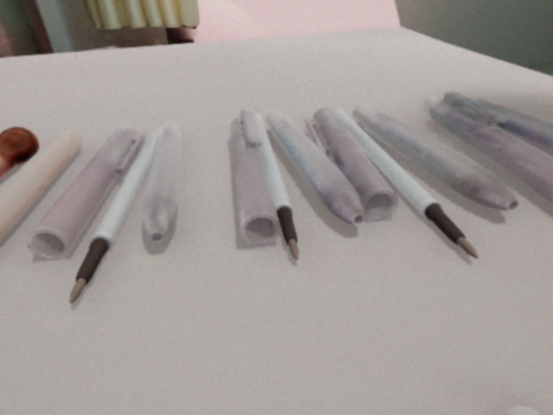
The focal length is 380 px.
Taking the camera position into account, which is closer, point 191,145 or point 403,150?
point 403,150

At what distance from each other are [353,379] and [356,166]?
0.067 meters

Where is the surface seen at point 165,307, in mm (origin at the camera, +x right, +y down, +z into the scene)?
(-25, 22, 84)

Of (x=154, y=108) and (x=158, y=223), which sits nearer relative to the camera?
(x=158, y=223)

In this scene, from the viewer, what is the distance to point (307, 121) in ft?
0.541

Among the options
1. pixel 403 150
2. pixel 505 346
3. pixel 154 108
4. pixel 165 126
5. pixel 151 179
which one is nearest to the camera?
pixel 505 346

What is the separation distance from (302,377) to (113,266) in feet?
0.188

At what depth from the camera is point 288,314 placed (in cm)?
8.1

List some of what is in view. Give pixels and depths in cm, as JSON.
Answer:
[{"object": "pen refill", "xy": [105, 243], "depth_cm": 10.0}]

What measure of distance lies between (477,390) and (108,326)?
0.235ft

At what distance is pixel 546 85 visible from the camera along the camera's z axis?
21.3cm

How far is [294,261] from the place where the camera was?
0.314ft

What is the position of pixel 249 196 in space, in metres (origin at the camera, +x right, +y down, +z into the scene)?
(-0.008, -0.003, 0.104)

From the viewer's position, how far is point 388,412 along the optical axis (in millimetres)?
62

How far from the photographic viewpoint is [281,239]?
0.104m

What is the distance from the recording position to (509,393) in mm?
64

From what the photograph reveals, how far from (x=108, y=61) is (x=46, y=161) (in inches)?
10.52

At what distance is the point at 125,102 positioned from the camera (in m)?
0.235
